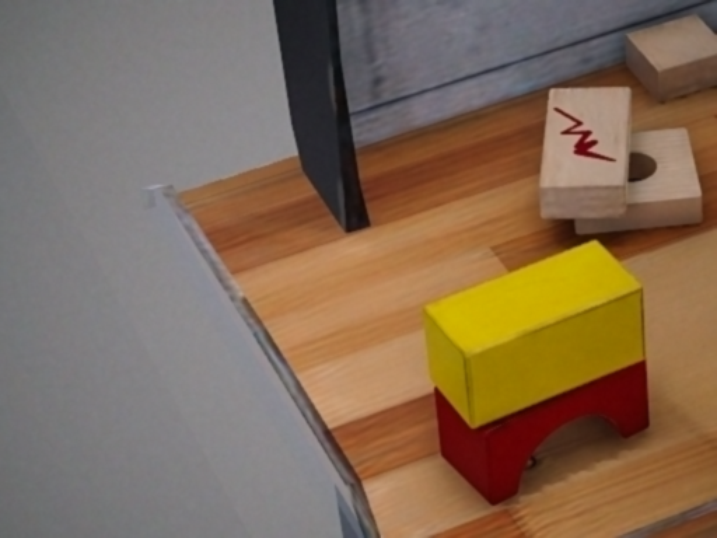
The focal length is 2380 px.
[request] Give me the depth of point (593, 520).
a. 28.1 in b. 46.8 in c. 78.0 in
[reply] a
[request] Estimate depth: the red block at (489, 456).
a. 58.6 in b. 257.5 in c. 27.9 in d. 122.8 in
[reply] c
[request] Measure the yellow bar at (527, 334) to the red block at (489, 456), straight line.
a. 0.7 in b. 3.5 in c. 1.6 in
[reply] c
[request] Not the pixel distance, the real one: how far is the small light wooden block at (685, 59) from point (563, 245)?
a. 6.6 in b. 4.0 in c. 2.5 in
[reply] b
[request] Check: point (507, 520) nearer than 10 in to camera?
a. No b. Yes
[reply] a
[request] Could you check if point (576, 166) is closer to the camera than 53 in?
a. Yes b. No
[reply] a
